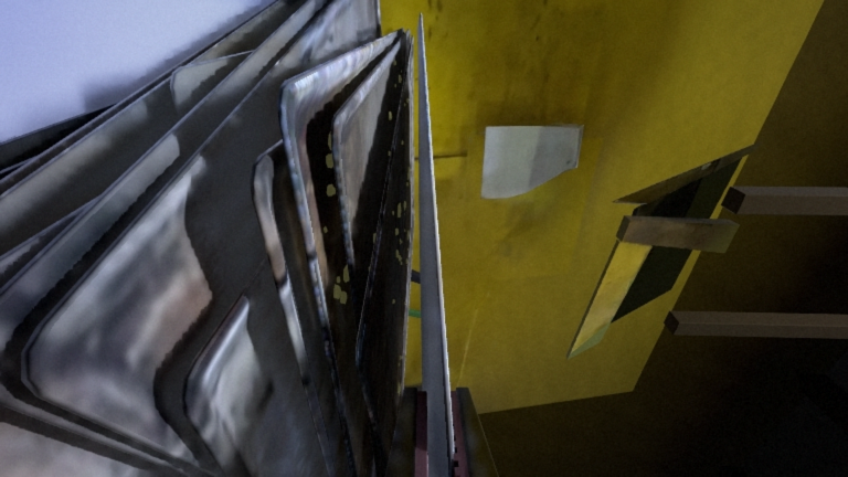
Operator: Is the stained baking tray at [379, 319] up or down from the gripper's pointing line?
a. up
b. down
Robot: b. down
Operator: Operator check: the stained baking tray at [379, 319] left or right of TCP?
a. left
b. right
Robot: a. left
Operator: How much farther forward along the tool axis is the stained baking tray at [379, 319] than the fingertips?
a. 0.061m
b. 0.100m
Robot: b. 0.100m
